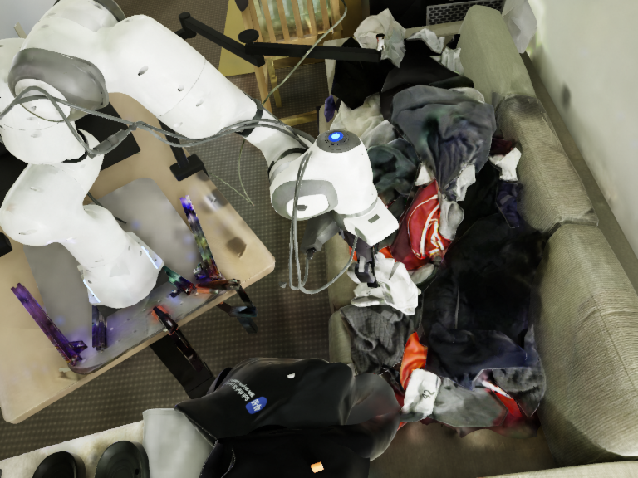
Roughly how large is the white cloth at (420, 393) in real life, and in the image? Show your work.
Actual span ≈ 13.4 cm
Endpoints: (412, 421), (428, 371)
Span in pixels = √((428 − 412)² + (421 − 371)²) = 52 px
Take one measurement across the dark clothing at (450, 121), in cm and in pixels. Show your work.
Actual span ≈ 26.1 cm
Endpoints: (414, 149), (480, 100)
Span in pixels = √((480 − 414)² + (149 − 100)²) = 82 px
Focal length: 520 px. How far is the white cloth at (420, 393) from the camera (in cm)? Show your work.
Depth = focal length × actual span / span in pixels = 520 × 13.4 / 52 = 134.0 cm
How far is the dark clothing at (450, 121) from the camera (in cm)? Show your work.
Depth = focal length × actual span / span in pixels = 520 × 26.1 / 82 = 165.5 cm
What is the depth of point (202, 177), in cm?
150.2
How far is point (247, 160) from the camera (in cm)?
283.9
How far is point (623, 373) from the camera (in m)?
1.092
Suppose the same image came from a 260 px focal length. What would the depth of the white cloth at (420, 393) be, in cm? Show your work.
Depth = focal length × actual span / span in pixels = 260 × 13.4 / 52 = 67.0 cm
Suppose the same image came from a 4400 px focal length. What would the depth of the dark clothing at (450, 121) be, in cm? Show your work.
Depth = focal length × actual span / span in pixels = 4400 × 26.1 / 82 = 1400.5 cm
